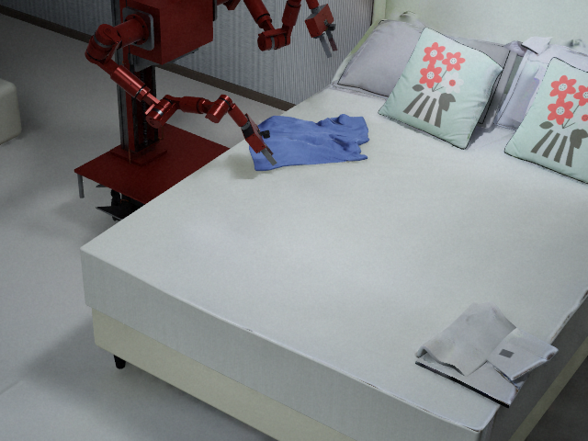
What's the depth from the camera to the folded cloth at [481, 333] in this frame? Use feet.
10.4 ft
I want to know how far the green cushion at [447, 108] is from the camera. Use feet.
14.0 ft
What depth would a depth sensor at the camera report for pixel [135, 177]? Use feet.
14.7 ft
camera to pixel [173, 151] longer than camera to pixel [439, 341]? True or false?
true
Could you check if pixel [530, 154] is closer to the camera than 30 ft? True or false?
true
